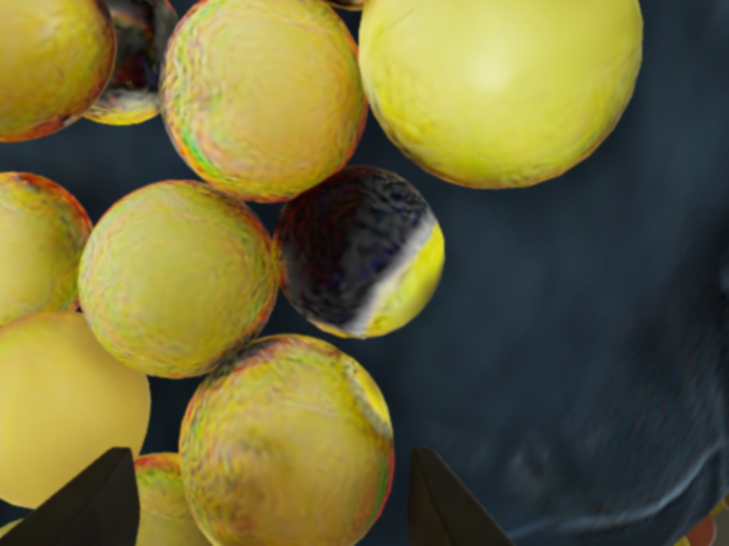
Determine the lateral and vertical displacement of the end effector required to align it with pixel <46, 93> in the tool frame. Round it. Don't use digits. Left by three centimetres, up by five centimetres
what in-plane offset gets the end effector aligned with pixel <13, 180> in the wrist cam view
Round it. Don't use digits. Left by five centimetres, up by four centimetres
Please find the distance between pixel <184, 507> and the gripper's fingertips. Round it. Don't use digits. Two centimetres
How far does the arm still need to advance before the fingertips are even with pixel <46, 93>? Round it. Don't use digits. Two centimetres
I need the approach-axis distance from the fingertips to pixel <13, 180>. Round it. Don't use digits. Three centimetres
